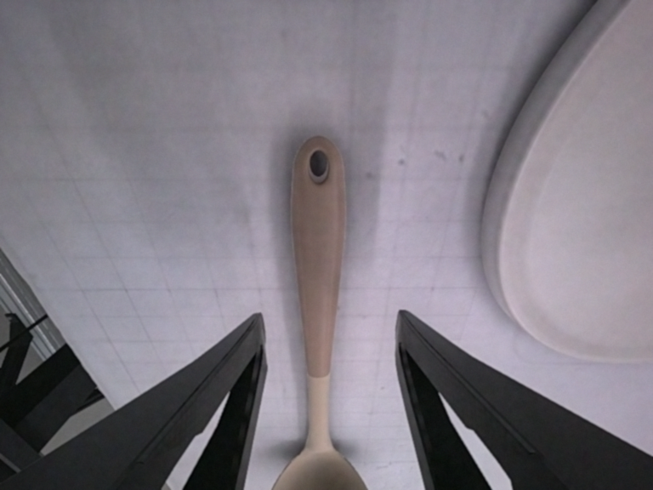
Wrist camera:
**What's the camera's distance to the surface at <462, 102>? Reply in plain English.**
Approximately 9.1 cm.

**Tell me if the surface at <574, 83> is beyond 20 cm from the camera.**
nope

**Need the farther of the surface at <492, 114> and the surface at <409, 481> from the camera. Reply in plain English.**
Looks like the surface at <409, 481>.

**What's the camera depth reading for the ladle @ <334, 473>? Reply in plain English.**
It's about 20.8 cm away.

